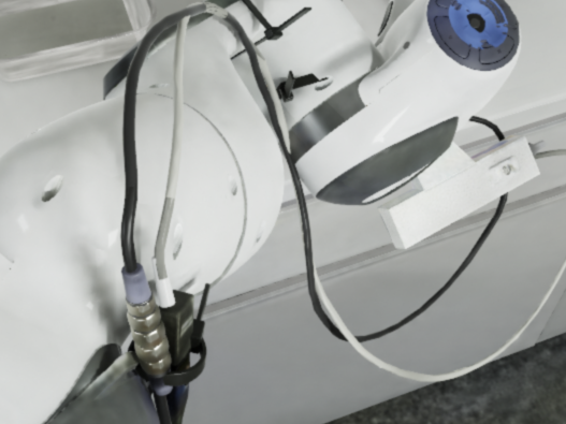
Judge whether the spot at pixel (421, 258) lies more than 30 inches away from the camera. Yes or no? Yes.
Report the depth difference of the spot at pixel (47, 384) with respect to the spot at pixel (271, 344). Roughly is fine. -42 inches.
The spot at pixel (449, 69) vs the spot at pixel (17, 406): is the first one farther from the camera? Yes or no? Yes.
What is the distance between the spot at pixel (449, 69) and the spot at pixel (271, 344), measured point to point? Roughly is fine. 33 inches.
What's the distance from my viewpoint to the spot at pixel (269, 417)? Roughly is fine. 75 inches.
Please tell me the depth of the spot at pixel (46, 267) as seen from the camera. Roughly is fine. 24 inches.
